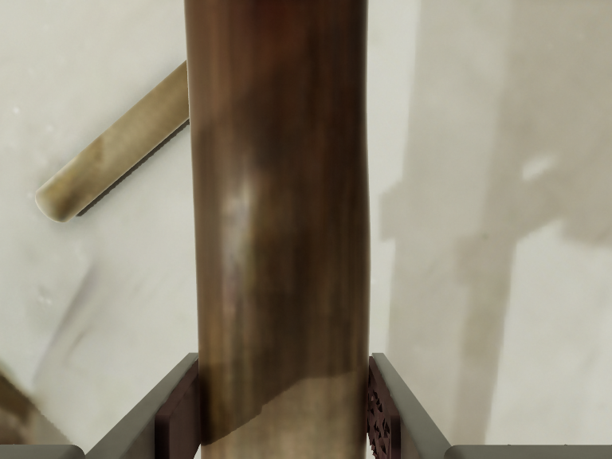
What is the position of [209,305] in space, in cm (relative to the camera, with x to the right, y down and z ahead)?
(-2.3, 1.8, 14.9)

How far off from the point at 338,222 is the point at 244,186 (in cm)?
2.3

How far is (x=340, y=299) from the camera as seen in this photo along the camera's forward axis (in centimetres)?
14.7

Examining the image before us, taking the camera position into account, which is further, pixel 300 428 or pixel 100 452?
pixel 300 428

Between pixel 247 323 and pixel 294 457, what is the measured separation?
0.119 ft

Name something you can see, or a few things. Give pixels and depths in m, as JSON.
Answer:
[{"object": "wooden peg", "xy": [57, 192], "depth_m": 0.287}]

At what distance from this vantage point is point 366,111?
144mm

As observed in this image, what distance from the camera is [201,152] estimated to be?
14.1cm

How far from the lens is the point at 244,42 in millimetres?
133

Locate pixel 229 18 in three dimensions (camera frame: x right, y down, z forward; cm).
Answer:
(-1.6, -4.5, 13.3)

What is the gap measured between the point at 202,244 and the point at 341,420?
5.5 cm

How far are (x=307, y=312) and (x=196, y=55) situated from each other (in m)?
0.064

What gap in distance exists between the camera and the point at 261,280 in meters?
0.145

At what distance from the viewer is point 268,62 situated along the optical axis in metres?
0.134

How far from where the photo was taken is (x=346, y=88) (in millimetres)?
137

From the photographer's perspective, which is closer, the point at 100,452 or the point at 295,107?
the point at 100,452

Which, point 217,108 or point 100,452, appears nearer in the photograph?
point 100,452

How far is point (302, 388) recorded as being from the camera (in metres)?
0.150
